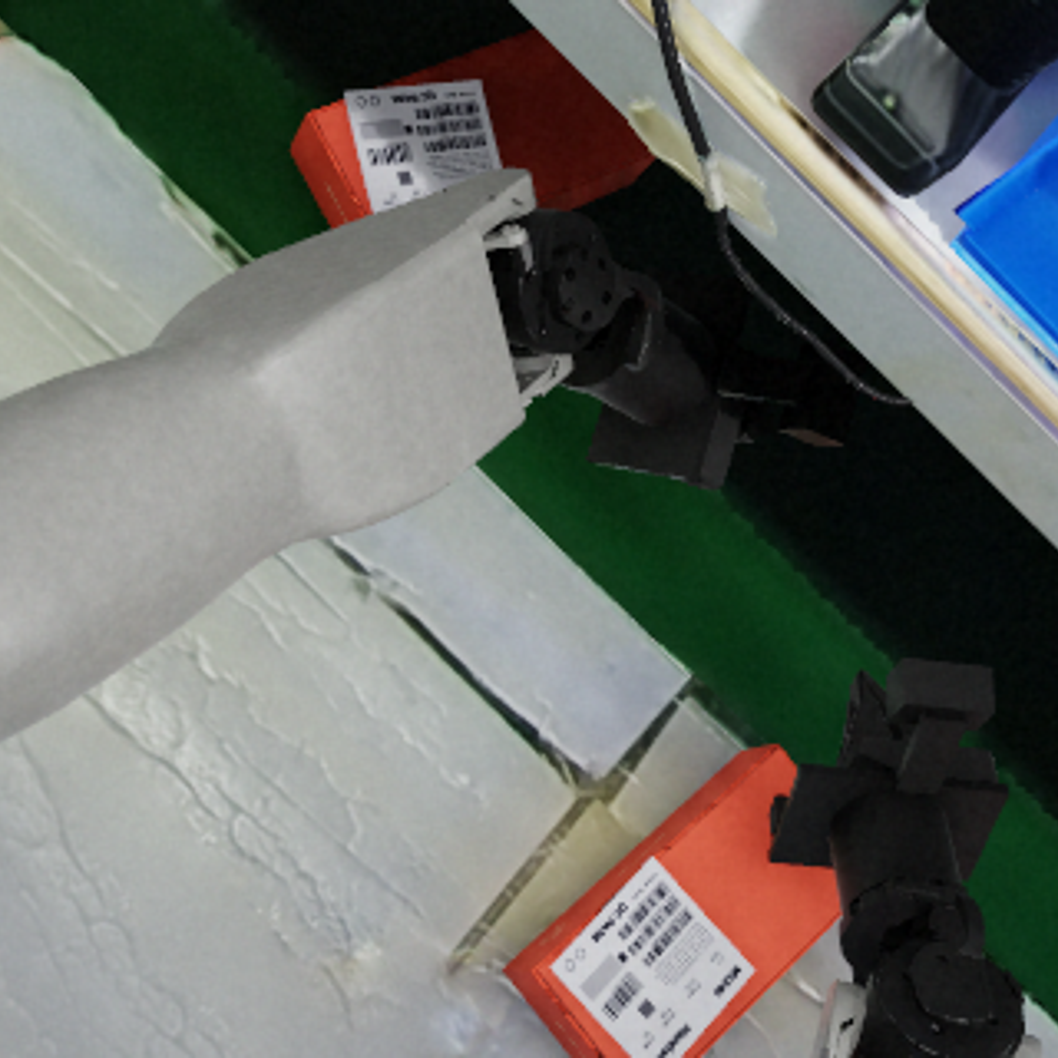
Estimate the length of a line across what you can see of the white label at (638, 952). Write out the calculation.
Physical size ~ 8.1 cm
Edges: (598, 912), (710, 1024)
Size in the image = sqrt((710 - 598)**2 + (1024 - 912)**2) = 158 px
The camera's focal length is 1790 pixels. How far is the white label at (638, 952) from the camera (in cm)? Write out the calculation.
Depth = focal length * physical size / size in the image = 1790 * 8.1 / 158 = 91.8 cm
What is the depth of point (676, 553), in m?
1.012
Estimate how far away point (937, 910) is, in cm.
79.8
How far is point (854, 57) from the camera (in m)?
0.580
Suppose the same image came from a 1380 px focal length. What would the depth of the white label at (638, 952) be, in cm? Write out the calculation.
Depth = focal length * physical size / size in the image = 1380 * 8.1 / 158 = 70.7 cm
